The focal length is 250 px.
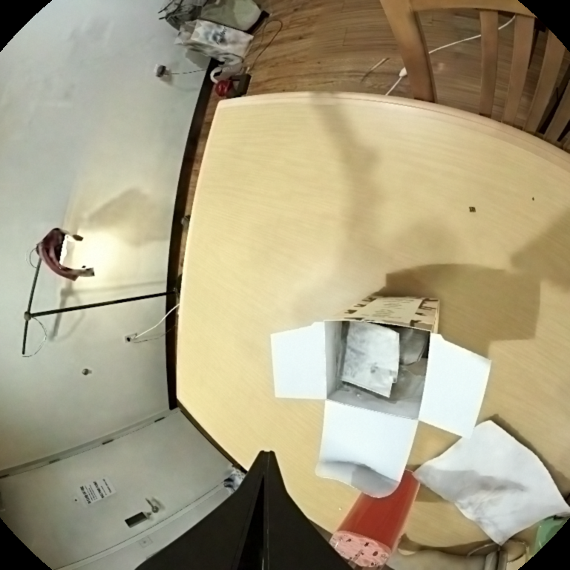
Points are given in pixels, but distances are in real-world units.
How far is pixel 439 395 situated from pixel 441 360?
0.026m

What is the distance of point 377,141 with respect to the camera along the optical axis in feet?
0.775

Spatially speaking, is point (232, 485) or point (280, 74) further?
point (232, 485)

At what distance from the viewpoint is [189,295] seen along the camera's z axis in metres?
0.491

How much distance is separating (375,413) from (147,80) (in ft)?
6.445

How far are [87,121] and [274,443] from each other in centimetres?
179.3

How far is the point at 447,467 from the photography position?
0.213m

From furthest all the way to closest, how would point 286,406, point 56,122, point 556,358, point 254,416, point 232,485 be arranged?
point 232,485 > point 56,122 > point 254,416 > point 286,406 > point 556,358

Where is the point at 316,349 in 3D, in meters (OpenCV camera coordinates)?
(0.025, 0.051, 0.192)

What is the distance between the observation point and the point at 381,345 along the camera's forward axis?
16.6cm

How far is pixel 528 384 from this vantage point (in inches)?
6.45

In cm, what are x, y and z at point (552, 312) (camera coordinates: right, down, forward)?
(26.2, 2.7, 14.7)

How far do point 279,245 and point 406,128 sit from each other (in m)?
0.217

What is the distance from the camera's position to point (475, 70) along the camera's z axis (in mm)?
561

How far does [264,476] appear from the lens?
68mm

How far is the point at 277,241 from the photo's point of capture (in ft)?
1.111

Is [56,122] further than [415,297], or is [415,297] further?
[56,122]
